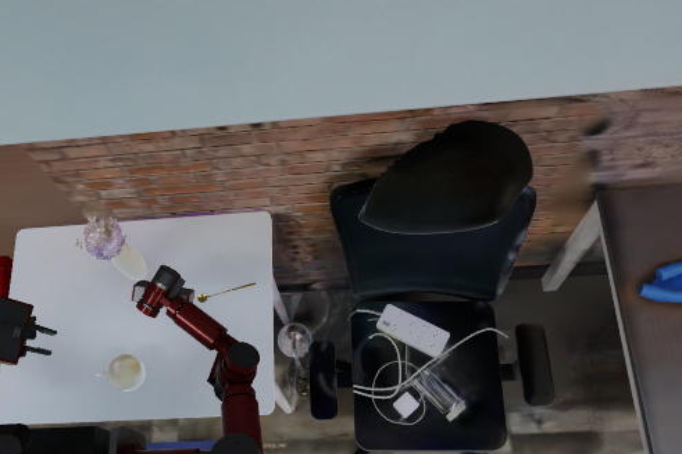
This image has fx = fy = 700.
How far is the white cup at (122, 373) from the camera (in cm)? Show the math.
Real size ≈ 10.5 cm
Edges: (111, 385), (138, 358)
Size in the image = √((138 - 111)² + (385 - 358)²) = 38 px
Depth = focal length · real size / size in the image = 700 · 10.5 / 38 = 193.4 cm
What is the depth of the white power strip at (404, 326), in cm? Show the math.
Real size ≈ 21.7 cm
Edges: (381, 315), (444, 346)
Size in the image = √((444 - 381)² + (346 - 315)²) = 70 px
Depth = focal length · real size / size in the image = 700 · 21.7 / 70 = 217.0 cm
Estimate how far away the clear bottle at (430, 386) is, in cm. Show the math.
Real size ≈ 14.7 cm
Edges: (416, 372), (452, 408)
Size in the image = √((452 - 416)² + (408 - 372)²) = 51 px
Depth = focal length · real size / size in the image = 700 · 14.7 / 51 = 201.8 cm
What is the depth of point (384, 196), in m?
1.62
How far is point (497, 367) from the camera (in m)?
2.16
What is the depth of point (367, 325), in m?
2.26
